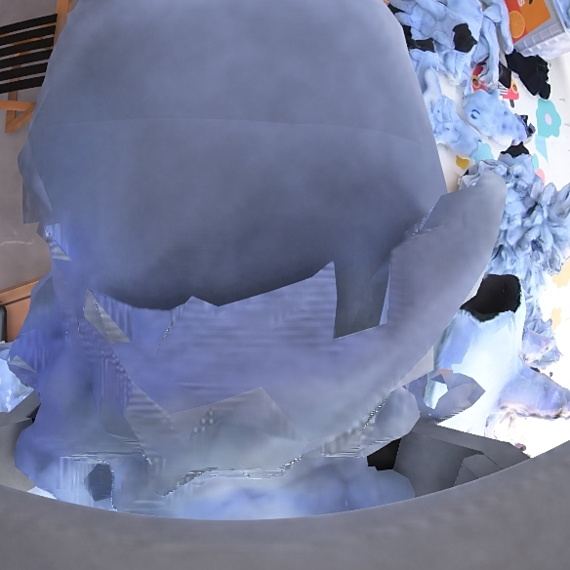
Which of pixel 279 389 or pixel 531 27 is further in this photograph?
pixel 531 27

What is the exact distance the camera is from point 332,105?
0.156 feet

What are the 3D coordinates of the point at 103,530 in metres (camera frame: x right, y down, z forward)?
(-0.017, 0.028, 0.030)

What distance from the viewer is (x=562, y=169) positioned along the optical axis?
3.534ft

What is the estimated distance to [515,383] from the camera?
296 mm

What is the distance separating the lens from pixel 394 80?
0.053 meters

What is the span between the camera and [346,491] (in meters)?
0.073

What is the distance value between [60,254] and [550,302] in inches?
59.28

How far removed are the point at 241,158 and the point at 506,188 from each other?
0.034m

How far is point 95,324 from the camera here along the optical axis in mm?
40

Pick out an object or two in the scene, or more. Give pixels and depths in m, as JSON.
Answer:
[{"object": "white plastic basket", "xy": [540, 27], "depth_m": 0.802}, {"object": "light blue glove", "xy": [305, 307], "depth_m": 0.032}, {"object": "small wooden stool", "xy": [62, 5], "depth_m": 0.517}]

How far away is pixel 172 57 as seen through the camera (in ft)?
0.146

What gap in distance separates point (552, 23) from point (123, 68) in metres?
1.382

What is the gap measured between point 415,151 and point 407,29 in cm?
111.3

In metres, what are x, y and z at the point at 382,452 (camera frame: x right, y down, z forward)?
(0.023, 0.038, 0.076)

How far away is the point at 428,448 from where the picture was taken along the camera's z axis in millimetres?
70

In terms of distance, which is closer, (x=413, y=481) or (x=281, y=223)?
(x=281, y=223)

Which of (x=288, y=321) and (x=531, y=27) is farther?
(x=531, y=27)
